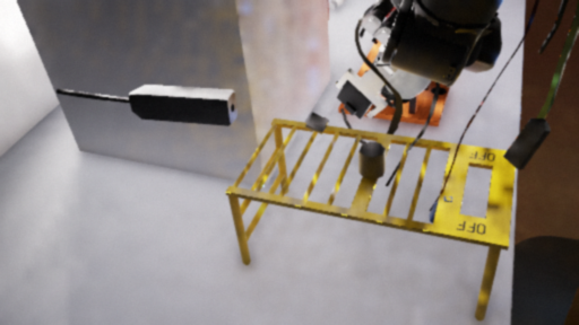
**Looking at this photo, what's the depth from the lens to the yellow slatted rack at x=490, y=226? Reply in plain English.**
The depth of the yellow slatted rack at x=490, y=226 is 38 centimeters.

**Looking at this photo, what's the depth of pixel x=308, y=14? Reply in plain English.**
The depth of pixel x=308, y=14 is 61 centimeters.

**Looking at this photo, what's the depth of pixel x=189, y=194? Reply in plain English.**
The depth of pixel x=189, y=194 is 58 centimeters.

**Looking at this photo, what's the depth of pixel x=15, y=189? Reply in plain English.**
The depth of pixel x=15, y=189 is 62 centimeters.

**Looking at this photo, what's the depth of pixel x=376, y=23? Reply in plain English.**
The depth of pixel x=376, y=23 is 56 centimeters.

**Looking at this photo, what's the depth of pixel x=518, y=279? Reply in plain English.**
The depth of pixel x=518, y=279 is 108 centimeters.

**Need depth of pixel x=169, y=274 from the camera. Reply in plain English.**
Seen from the camera, pixel x=169, y=274 lies at a depth of 50 centimeters.

